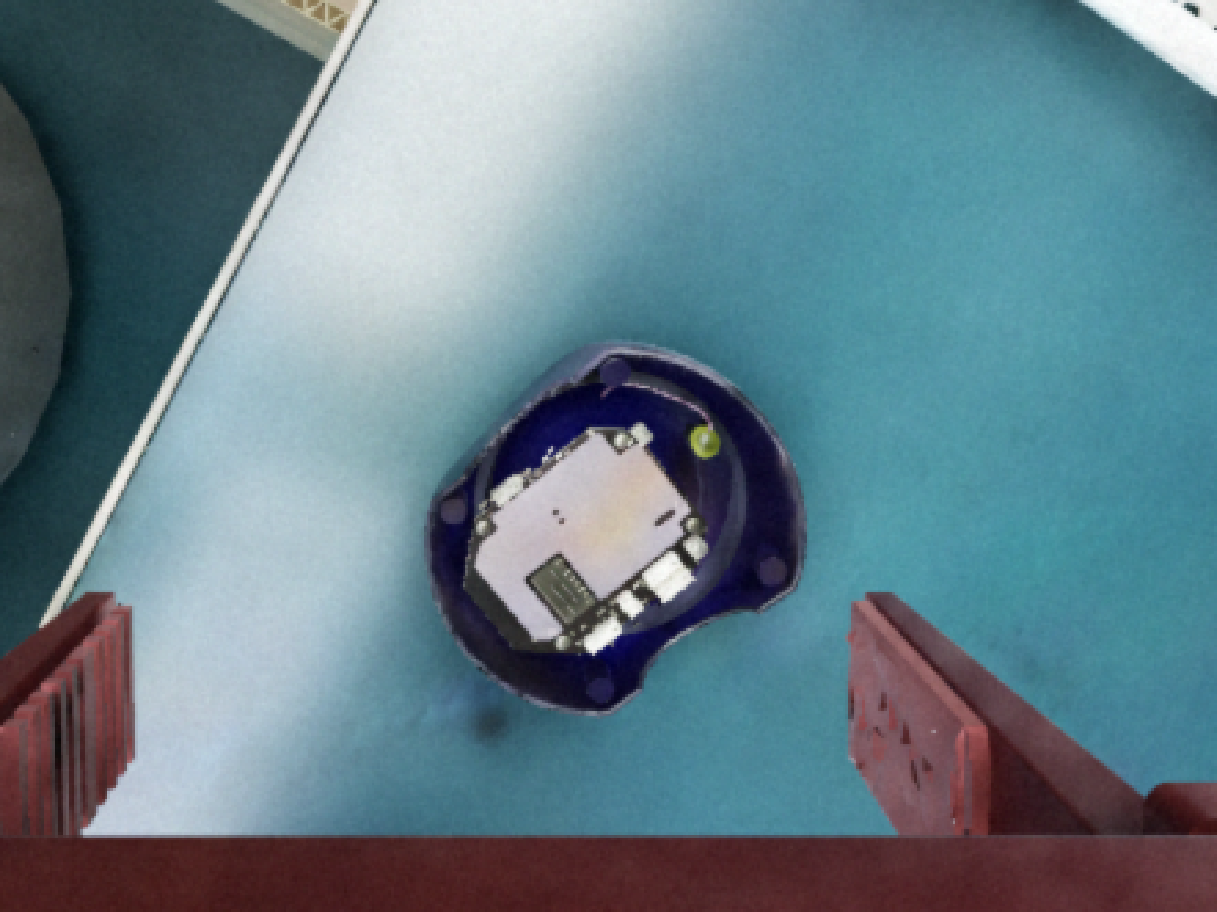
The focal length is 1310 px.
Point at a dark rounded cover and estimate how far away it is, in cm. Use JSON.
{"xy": [596, 560], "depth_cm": 36.7}
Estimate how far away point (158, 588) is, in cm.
39.9
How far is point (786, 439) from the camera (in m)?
0.40
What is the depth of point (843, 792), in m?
0.42
